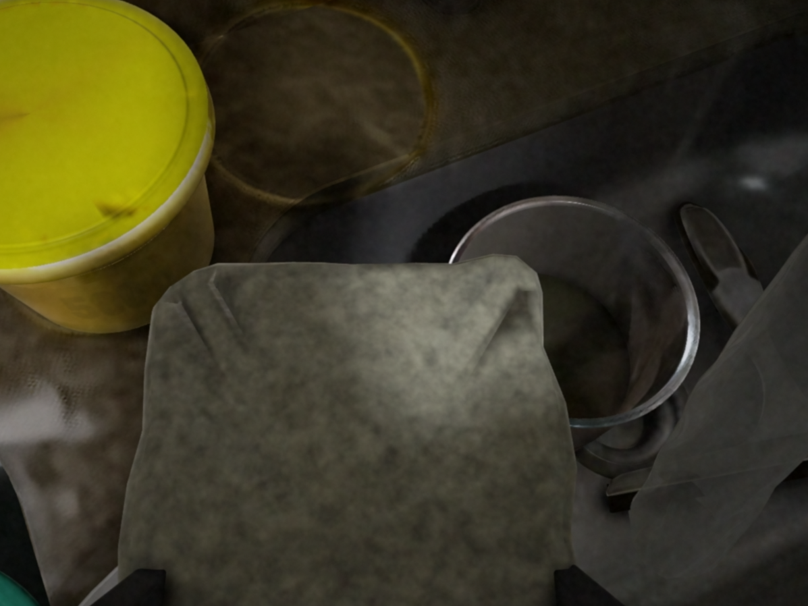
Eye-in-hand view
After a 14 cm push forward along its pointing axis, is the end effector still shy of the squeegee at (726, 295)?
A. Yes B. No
A. Yes

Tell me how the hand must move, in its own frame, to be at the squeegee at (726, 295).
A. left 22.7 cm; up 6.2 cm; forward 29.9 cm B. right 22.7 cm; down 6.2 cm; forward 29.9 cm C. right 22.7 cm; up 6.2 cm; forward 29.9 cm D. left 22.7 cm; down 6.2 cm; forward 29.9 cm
B. right 22.7 cm; down 6.2 cm; forward 29.9 cm

